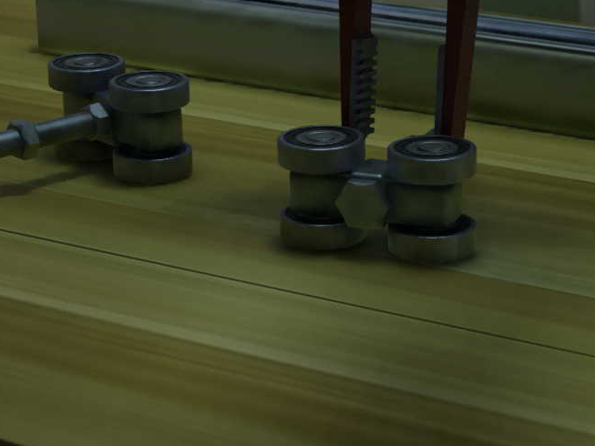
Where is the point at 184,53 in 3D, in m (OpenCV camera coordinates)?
(-0.057, -0.087, 1.108)

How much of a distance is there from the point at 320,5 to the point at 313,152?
270 millimetres

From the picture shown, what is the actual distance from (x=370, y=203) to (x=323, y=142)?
0.033m

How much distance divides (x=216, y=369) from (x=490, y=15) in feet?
1.203

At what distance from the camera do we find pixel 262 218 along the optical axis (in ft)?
2.926

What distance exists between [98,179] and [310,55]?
161 mm

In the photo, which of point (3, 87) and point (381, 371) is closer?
point (381, 371)

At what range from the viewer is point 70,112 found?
3.212 ft

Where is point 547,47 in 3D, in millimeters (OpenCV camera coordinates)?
(114, -80, 992)

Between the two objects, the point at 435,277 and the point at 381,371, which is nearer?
the point at 381,371

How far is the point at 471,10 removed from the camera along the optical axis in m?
0.860

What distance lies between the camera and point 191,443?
68.3cm

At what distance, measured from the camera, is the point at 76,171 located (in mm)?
961

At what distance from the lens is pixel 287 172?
0.952 metres

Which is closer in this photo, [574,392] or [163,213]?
[574,392]

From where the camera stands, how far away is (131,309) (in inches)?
31.35

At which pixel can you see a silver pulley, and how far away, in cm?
[347,192], 83.5 cm

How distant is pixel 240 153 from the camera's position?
98.1 centimetres
